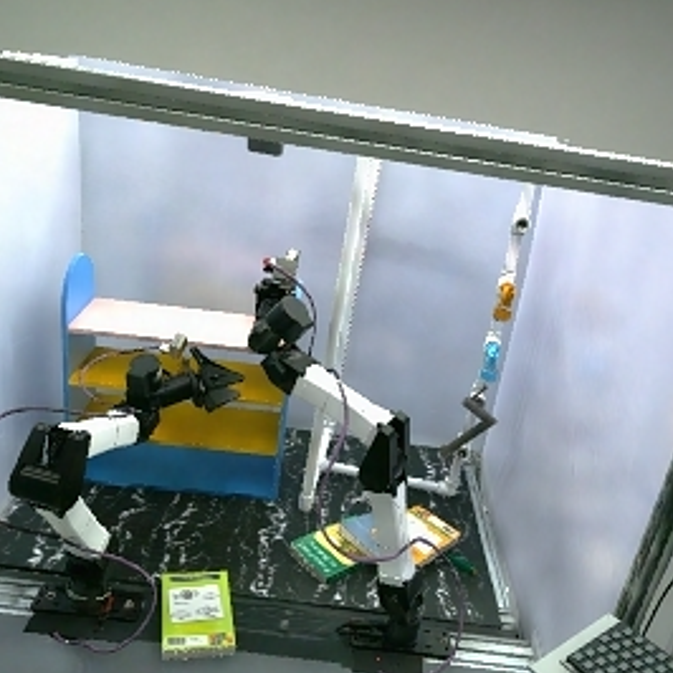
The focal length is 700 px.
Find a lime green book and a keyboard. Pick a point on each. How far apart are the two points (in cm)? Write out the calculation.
Lime green book: pixel (188, 626), depth ≈ 130.4 cm
Keyboard: pixel (621, 661), depth ≈ 87.3 cm
Gap across the image ≈ 65.9 cm
Depth gap = 130.4 - 87.3 = 43.1 cm
Straight-line distance = sqrt(gap across the image^2 + depth gap^2) = sqrt(65.9^2 + 43.1^2) = 78.7 cm
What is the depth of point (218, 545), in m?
1.557
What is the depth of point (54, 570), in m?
1.415
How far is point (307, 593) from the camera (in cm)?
146.1
